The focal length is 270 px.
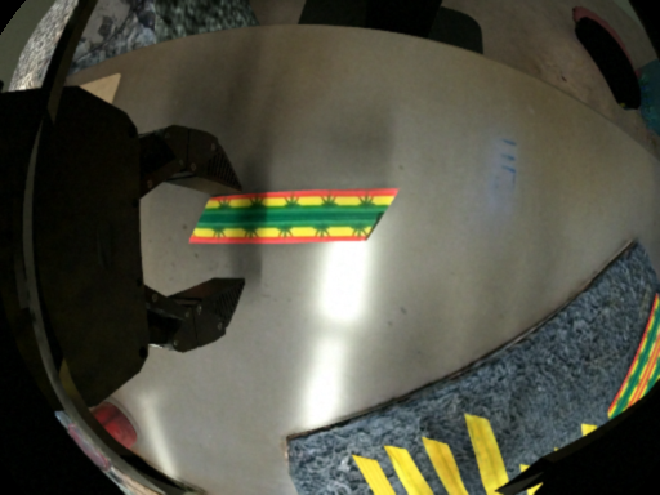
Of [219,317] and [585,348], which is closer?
[219,317]

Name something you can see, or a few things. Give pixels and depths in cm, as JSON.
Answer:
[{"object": "green red yellow patterned strip", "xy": [300, 221], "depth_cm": 23.9}, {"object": "grey speckled mat", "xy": [605, 337], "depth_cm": 18.9}]

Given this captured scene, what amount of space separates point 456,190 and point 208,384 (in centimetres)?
33.6

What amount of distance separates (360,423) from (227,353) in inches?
6.18

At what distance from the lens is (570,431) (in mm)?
173

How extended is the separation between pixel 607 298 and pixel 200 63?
22.02 inches

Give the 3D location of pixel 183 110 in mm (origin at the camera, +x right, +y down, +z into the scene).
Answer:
(-161, -151, 241)

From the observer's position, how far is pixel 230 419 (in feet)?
0.86

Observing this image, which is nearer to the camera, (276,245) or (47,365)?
(47,365)

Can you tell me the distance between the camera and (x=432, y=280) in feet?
0.78

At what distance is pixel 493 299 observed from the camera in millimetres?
235

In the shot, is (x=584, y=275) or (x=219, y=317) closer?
(x=219, y=317)

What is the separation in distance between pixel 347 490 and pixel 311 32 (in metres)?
0.51

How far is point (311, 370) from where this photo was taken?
251 millimetres

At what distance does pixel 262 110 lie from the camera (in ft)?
0.78

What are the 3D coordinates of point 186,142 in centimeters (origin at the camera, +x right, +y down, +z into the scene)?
(-7.2, -5.3, 11.6)

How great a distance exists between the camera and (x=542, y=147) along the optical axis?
0.22 meters

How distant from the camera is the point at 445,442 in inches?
8.36
